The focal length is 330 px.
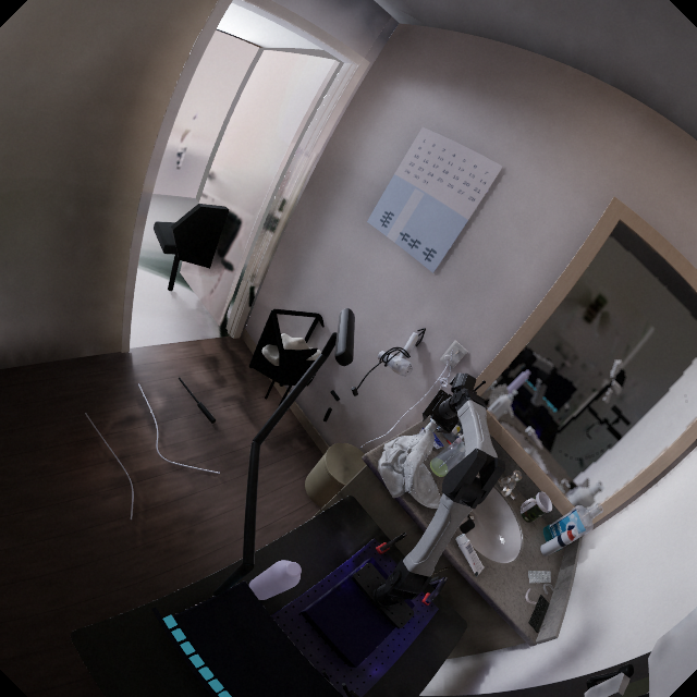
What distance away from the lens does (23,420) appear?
3.427 feet

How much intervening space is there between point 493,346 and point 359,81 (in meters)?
1.612

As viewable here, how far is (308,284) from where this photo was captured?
1.885 m

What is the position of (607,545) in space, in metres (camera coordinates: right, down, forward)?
(0.959, 0.729, 0.782)

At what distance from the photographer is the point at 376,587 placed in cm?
67.6

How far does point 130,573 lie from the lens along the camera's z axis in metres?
0.913

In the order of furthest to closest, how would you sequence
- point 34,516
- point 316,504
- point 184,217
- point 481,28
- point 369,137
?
point 184,217 → point 316,504 → point 369,137 → point 481,28 → point 34,516

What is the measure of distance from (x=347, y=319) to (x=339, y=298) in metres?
1.100

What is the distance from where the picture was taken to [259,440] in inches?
21.63

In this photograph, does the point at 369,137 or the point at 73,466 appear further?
the point at 369,137

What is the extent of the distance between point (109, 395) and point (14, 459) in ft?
2.228

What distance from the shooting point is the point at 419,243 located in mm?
1382

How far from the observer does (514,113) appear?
98.5cm

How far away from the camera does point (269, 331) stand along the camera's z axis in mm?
1727

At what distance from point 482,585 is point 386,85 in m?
2.211

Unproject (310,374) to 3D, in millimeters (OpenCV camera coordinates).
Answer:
(-74, 51, 642)

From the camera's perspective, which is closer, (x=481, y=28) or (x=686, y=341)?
(x=686, y=341)
